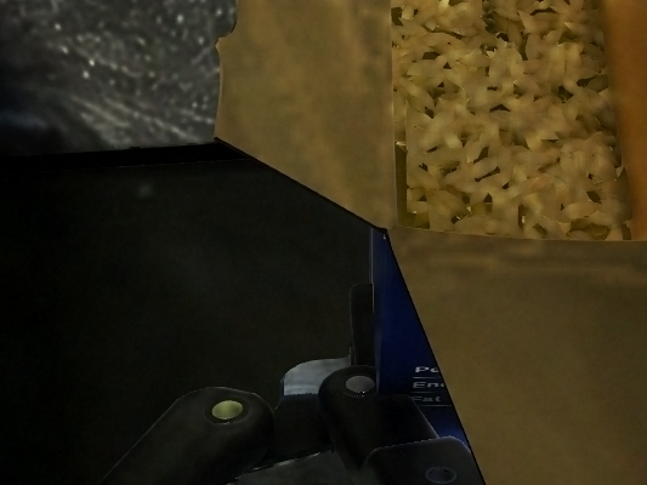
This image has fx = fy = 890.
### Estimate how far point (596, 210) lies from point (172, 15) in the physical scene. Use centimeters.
About 27.6 centimeters.

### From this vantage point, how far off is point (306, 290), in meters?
0.395 meters from the camera.

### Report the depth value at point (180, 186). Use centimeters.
The camera is 43.5 centimeters from point (180, 186).

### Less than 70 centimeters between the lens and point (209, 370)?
yes

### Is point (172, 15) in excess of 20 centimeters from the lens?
yes

